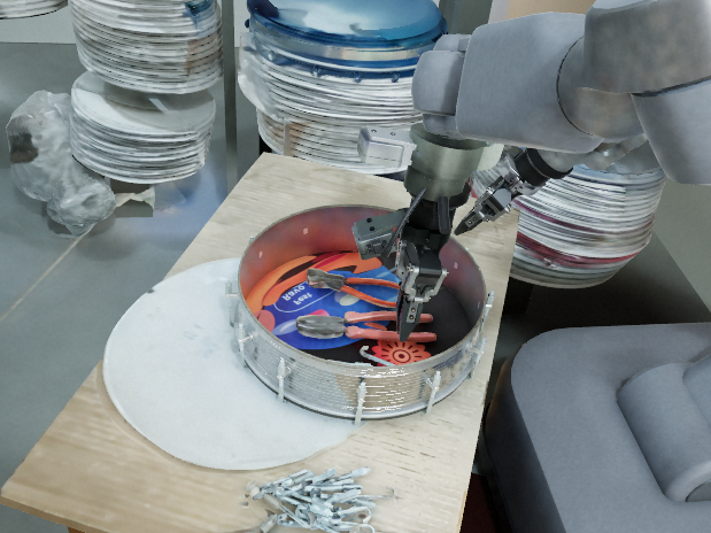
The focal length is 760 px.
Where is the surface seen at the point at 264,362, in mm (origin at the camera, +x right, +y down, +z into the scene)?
(-107, 113, 900)

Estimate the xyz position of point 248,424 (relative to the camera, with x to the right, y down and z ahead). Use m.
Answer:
(-0.123, 0.182, 0.875)

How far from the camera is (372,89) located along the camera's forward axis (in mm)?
1291

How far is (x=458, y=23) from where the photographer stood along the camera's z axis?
1255 millimetres

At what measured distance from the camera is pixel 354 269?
1094mm

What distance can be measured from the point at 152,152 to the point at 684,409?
1.137m

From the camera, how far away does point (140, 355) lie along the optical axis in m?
0.941

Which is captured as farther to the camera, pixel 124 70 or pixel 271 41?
pixel 124 70

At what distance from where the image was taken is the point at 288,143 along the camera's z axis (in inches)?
54.60

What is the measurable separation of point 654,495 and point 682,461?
66mm

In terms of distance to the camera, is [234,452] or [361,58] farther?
[361,58]

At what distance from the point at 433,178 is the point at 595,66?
0.334m

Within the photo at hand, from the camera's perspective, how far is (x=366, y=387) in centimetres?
85.6

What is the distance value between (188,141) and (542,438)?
97.3cm

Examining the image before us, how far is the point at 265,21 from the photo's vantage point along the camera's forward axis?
1.307 meters

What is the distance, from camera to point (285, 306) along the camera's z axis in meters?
1.022

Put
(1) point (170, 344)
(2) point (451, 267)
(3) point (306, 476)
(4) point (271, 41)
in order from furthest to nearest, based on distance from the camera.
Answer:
(4) point (271, 41) > (2) point (451, 267) > (1) point (170, 344) > (3) point (306, 476)
